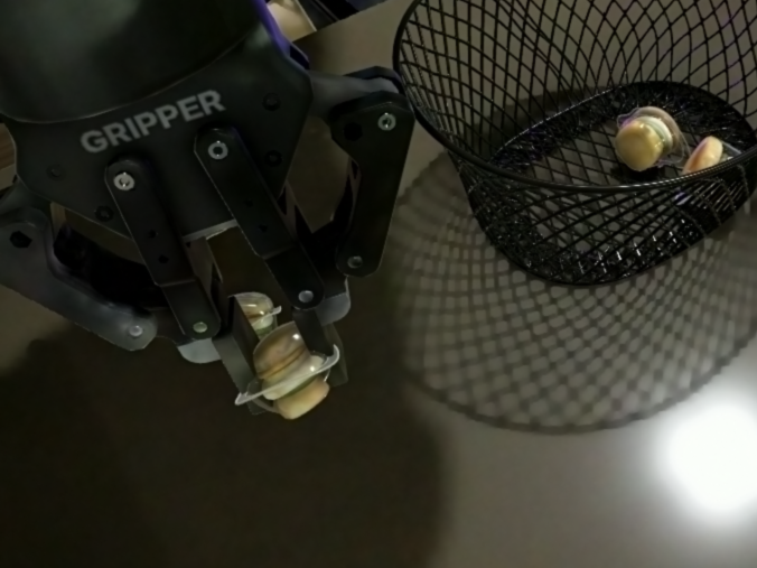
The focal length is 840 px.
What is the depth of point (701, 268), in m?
0.392
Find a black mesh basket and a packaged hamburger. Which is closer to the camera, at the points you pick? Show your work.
Black mesh basket: pixel (741, 168), depth: about 32.9 cm
Packaged hamburger: pixel (648, 136), depth: about 40.8 cm
Depths: 32.9 < 40.8
Answer: black mesh basket
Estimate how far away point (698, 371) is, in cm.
36.3
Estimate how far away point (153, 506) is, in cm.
36.7
